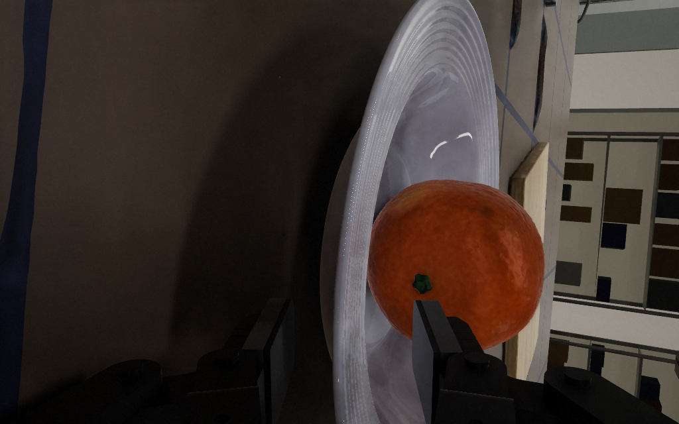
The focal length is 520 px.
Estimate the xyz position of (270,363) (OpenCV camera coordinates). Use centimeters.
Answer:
(-1.6, 3.4, 11.8)

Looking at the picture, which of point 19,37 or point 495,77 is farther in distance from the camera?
point 495,77

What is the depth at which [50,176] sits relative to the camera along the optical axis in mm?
101

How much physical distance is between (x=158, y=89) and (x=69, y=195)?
3.4 centimetres

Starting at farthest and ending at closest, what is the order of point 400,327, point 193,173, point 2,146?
point 400,327, point 193,173, point 2,146

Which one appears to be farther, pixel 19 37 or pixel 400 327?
pixel 400 327

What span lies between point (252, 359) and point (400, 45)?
9.9cm

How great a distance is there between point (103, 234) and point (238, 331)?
4.4 cm

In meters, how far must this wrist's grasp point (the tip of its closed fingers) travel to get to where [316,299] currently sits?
0.054

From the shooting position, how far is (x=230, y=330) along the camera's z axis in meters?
0.155

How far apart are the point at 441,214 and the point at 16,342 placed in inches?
5.64

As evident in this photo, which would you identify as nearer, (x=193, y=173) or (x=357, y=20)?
(x=193, y=173)

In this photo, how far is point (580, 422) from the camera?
93 millimetres

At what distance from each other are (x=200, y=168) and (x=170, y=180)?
0.036 ft

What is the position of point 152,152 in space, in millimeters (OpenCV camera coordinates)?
(-44, -14, 123)

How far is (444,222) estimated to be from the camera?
19.5 centimetres

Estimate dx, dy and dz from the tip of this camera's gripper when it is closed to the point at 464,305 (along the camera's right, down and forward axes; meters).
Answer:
(0.042, -0.002, 0.042)

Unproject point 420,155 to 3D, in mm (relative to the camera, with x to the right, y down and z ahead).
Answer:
(43, -30, 275)

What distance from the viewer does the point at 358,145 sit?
136 millimetres

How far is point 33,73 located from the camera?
9.6 centimetres

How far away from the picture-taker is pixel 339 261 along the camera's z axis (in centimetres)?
13.2

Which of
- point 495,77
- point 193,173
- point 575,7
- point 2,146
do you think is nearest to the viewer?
point 2,146

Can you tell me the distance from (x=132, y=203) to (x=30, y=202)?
0.024 metres

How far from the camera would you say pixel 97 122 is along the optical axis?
0.357 ft

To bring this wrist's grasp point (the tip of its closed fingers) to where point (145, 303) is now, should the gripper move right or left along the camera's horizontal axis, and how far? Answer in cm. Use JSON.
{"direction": "left", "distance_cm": 5.0}

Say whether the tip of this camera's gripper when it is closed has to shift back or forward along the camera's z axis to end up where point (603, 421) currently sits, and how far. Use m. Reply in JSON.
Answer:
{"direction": "back", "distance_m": 0.061}

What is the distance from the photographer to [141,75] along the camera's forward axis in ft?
0.388
